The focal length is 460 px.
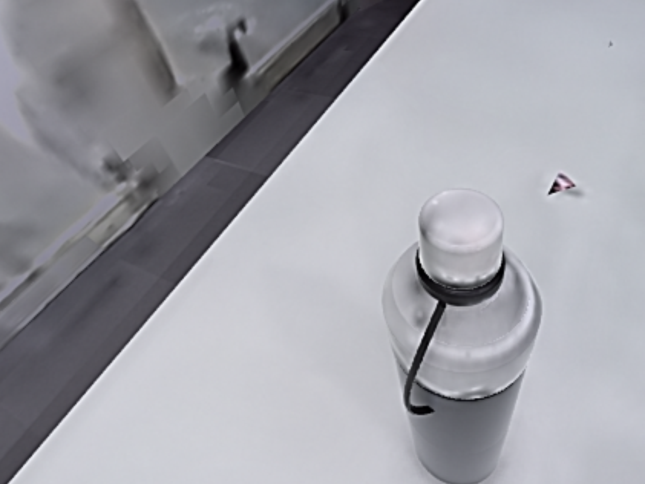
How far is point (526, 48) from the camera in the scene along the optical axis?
621 millimetres

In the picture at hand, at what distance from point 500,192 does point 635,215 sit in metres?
0.125

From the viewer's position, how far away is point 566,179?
0.463 metres

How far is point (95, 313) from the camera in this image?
144.0 cm

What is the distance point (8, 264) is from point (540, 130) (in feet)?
4.670

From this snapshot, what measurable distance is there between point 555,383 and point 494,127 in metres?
0.308

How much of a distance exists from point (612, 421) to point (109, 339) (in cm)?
132.5

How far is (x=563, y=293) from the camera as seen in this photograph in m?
0.394

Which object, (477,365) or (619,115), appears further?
(619,115)

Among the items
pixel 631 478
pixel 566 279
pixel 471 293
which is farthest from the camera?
pixel 566 279

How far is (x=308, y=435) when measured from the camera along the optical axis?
1.219ft

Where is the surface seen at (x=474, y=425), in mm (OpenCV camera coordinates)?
(73, 86, 223)

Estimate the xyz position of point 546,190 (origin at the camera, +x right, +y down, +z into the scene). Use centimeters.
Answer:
(23.4, -5.4, 46.3)

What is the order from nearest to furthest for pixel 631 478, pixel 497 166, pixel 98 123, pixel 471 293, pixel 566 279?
pixel 471 293 → pixel 631 478 → pixel 566 279 → pixel 497 166 → pixel 98 123

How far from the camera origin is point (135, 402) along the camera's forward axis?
1.383 feet

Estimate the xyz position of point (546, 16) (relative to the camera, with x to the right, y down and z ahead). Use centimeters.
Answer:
(34.6, -34.9, 66.1)

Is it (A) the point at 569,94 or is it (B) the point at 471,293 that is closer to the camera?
(B) the point at 471,293

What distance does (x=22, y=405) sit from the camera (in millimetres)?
1303

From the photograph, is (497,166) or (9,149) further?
(9,149)

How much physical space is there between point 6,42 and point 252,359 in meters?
1.185

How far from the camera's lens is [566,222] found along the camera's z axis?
17.12 inches

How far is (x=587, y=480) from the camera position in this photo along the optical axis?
31.4 cm

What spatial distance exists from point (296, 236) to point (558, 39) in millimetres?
480
